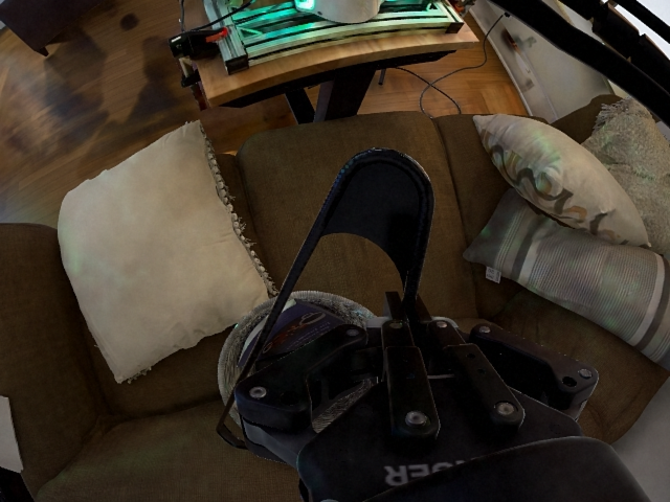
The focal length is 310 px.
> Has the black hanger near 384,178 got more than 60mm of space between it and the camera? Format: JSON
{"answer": true}
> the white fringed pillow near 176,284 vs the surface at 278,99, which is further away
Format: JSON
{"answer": "surface at 278,99"}
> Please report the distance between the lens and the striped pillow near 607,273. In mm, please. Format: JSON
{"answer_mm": 485}
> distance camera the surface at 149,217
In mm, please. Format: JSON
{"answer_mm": 505}
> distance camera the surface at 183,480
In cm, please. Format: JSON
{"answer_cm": 37.7}
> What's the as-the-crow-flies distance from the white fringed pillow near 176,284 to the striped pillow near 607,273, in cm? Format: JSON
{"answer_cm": 90.6}
